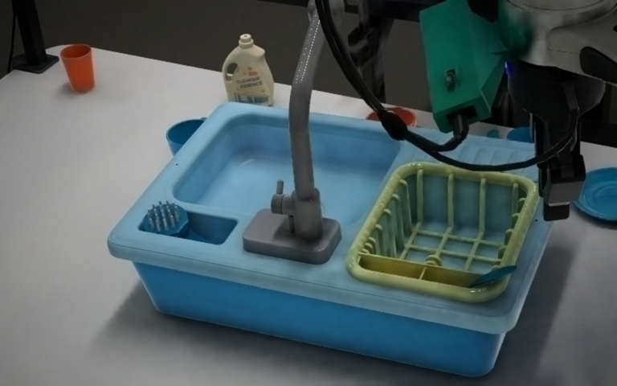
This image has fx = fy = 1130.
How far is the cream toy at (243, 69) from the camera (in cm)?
141.9
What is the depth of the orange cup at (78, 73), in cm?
150.7
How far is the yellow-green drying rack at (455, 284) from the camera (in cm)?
102.2
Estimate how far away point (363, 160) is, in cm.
119.5
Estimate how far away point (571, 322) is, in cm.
105.1
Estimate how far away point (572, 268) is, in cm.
111.4
